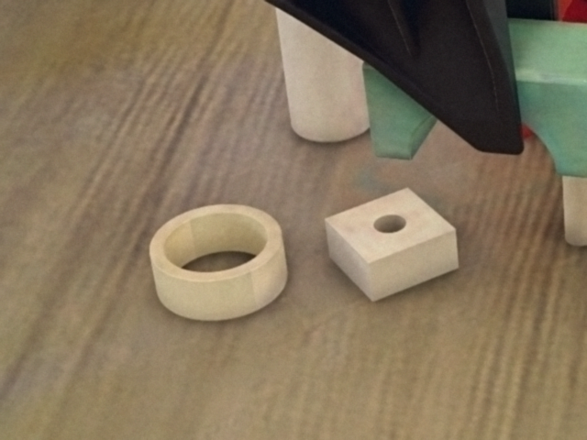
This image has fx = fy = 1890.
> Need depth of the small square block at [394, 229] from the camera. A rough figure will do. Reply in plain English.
The small square block at [394, 229] is at a depth of 23 inches.
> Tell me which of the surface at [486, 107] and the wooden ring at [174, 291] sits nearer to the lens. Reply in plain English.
Between the surface at [486, 107] and the wooden ring at [174, 291], the one that comes first in depth is the surface at [486, 107].
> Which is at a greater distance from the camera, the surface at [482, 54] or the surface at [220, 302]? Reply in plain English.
Of the surface at [482, 54] and the surface at [220, 302], the one farther from the camera is the surface at [220, 302].
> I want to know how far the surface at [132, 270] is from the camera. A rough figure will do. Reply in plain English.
In camera coordinates, the surface at [132, 270] has a depth of 23 inches.
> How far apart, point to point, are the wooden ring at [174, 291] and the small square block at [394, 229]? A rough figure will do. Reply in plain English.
A string stretched from the wooden ring at [174, 291] to the small square block at [394, 229] would measure 3 inches.
